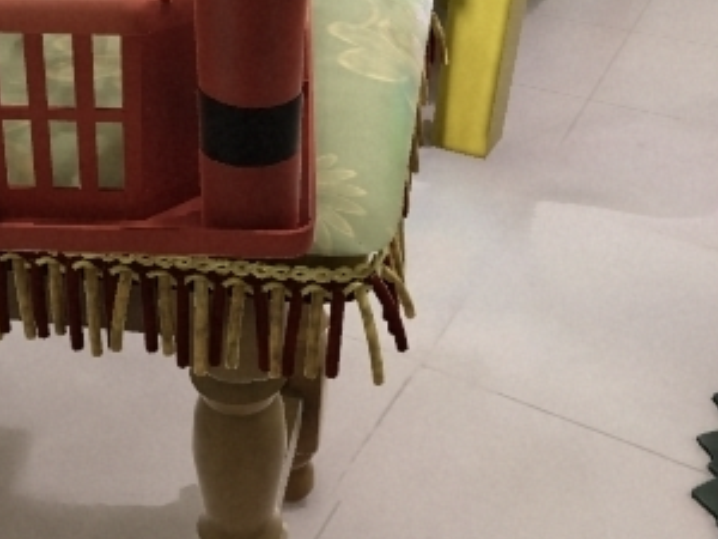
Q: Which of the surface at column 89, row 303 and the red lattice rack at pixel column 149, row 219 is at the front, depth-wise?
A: the red lattice rack at pixel column 149, row 219
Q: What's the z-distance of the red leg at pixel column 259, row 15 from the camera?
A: 25.6 cm
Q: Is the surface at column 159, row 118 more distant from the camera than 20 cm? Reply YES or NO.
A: YES
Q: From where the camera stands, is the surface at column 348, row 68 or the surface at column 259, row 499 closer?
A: the surface at column 348, row 68
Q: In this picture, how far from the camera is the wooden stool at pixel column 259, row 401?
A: 48.6 cm
